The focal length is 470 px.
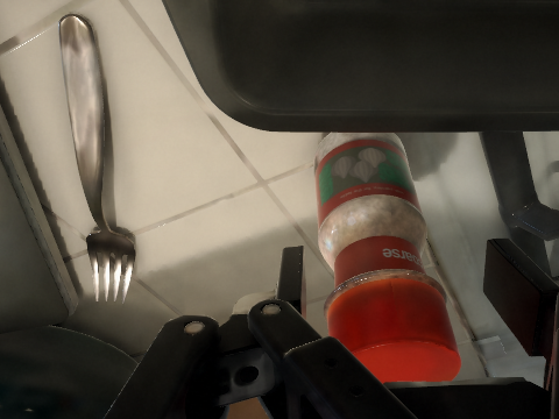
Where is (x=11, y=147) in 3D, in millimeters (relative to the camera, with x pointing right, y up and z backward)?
(-120, 28, -219)

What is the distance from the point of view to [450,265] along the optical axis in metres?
0.306

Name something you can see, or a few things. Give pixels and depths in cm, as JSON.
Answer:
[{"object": "fork", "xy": [72, 40], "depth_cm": 18.9}, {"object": "red capped spice jar", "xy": [362, 243], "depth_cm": 17.1}]

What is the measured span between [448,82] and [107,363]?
0.296 m

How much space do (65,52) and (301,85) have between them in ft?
0.360

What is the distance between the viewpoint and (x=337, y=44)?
146 millimetres

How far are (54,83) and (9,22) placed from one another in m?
0.027

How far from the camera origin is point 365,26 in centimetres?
15.1

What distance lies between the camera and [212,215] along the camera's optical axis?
0.264m

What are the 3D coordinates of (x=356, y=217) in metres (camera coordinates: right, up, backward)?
(0.029, -0.003, -0.176)

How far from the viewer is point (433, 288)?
156 millimetres

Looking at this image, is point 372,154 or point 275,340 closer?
point 275,340

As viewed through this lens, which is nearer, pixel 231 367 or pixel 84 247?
pixel 231 367

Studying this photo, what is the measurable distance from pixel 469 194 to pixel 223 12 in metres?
0.197

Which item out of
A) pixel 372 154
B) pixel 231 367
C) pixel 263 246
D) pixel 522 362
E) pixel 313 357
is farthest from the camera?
pixel 522 362

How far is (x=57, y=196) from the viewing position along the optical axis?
0.254 meters

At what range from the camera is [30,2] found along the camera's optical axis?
183 mm

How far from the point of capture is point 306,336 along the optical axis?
0.106m
